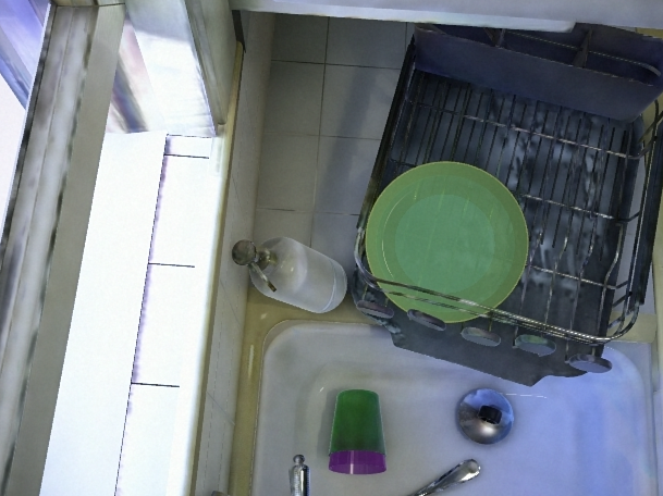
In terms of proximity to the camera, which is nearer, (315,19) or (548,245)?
(548,245)

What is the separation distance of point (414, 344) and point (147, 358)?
14.67 inches

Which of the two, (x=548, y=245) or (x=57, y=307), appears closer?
(x=57, y=307)

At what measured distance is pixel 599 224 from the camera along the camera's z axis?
106.2cm

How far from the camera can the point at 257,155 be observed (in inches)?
41.21

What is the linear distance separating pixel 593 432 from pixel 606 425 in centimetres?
3.8

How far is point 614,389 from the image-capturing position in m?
1.08

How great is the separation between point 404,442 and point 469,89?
0.49 metres

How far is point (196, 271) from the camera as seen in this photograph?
2.491 feet

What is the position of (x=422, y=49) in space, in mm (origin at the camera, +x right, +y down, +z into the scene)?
(112, -243, 1023)

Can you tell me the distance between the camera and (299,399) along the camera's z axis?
1.15 meters

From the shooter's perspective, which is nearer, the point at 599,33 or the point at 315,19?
the point at 599,33

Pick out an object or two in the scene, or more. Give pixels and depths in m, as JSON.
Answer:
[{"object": "soap dispenser", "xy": [305, 275], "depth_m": 0.907}, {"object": "silver metal handle", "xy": [297, 488], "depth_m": 0.774}, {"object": "green cup", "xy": [365, 429], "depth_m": 1.088}, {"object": "grey dish rack", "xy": [562, 152], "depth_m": 1.093}, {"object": "metal kettle lid", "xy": [491, 407], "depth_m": 1.121}]

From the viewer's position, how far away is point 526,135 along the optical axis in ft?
3.62

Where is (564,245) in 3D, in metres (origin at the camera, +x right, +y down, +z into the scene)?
(0.272, -0.003, 0.974)

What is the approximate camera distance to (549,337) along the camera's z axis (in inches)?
39.63

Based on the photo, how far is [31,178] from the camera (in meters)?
0.49

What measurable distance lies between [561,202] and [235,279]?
442 millimetres
